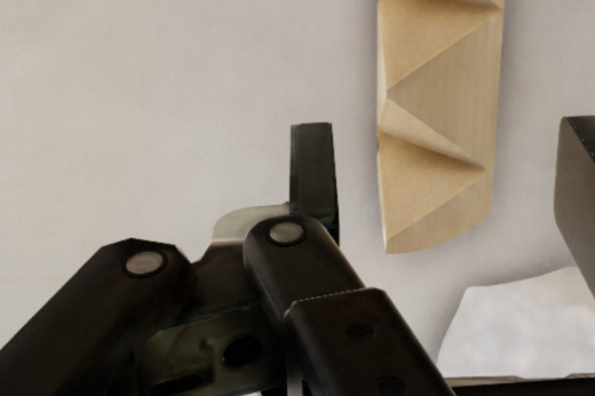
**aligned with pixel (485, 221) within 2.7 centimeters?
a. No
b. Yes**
a.

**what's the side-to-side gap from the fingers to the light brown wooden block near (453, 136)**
right 0.5 centimeters

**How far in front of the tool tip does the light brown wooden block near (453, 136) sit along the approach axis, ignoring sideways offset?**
1.9 centimeters

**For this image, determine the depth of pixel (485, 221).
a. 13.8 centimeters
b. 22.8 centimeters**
b.

